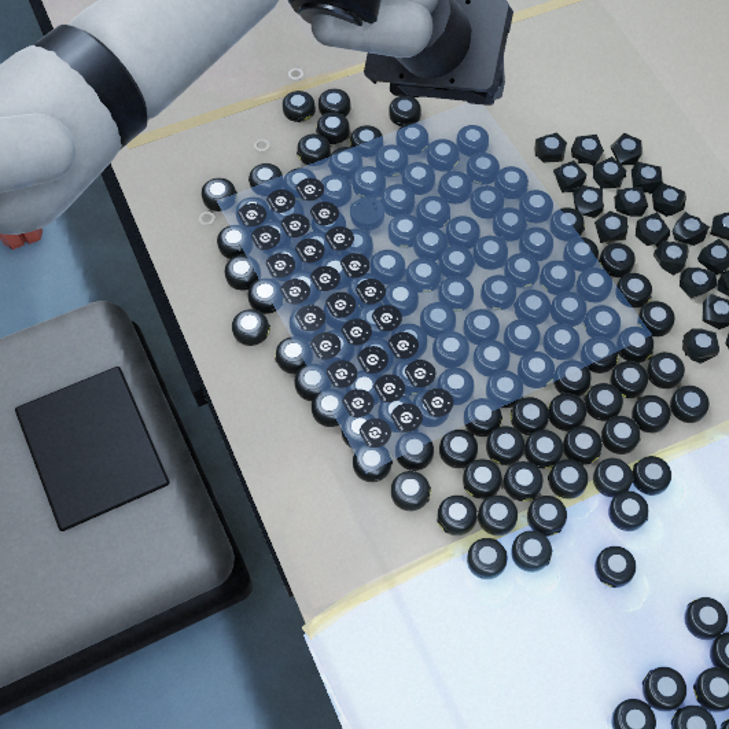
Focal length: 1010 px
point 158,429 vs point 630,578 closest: Point 630,578
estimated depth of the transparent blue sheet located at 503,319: 0.812 m
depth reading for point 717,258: 0.836 m
